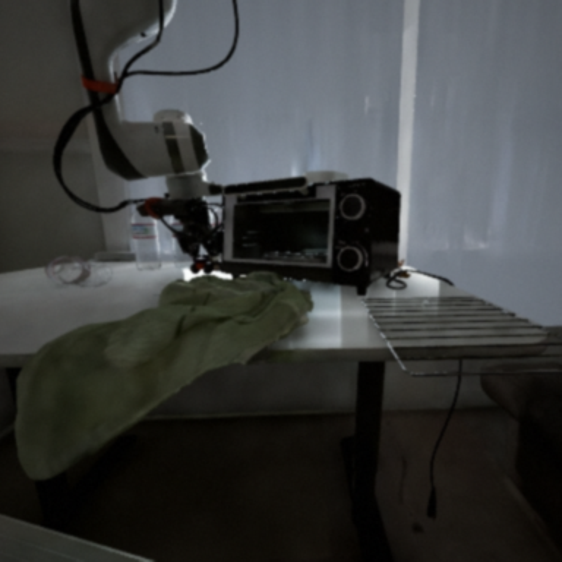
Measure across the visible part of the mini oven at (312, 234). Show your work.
Actual size ≈ 40.1 cm
Opposite edges: (221, 231), (399, 237)
Apparent size = √((399 − 221)² + (237 − 231)²) = 178 px
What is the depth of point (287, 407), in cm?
130.3
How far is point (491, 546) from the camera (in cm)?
76.6
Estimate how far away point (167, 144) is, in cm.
50.5
